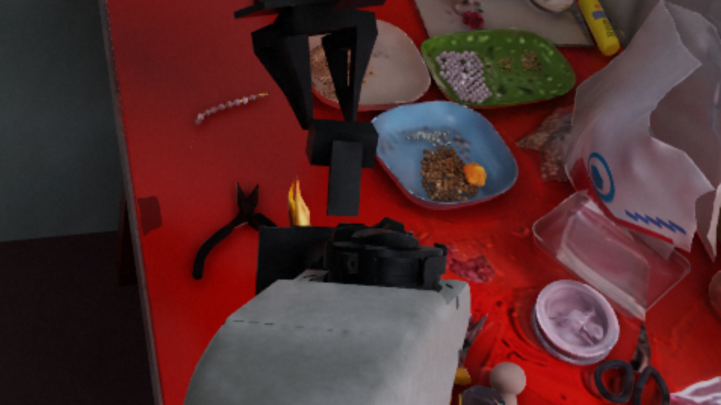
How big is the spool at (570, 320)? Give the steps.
Physical size ≈ 7.6 cm
Edges: (538, 299), (612, 348)
Apparent size = √((612 − 538)² + (348 − 299)²) = 89 px
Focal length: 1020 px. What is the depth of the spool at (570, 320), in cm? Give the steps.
Distance from the camera = focal length × physical size / apparent size = 1020 × 7.6 / 89 = 87.1 cm
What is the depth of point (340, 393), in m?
0.40
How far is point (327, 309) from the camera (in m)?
0.47
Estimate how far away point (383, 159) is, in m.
0.99
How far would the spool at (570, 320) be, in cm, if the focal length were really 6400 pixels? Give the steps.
Distance from the camera = focal length × physical size / apparent size = 6400 × 7.6 / 89 = 546.5 cm
